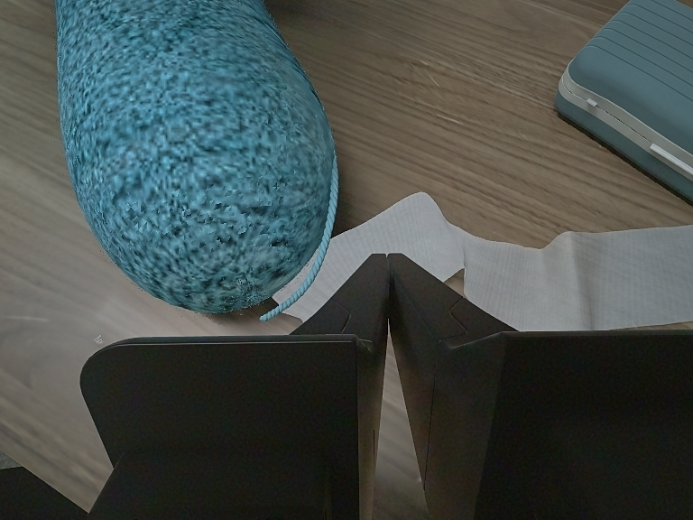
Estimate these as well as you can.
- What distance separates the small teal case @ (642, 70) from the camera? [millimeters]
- Approx. 210 mm.
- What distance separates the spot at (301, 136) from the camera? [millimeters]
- Approx. 162 mm.
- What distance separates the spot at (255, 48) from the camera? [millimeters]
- Approx. 164 mm.
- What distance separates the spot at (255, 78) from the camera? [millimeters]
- Approx. 155 mm.
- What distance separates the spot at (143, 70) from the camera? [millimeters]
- Approx. 146 mm.
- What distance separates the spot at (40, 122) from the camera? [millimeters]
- Approx. 267 mm.
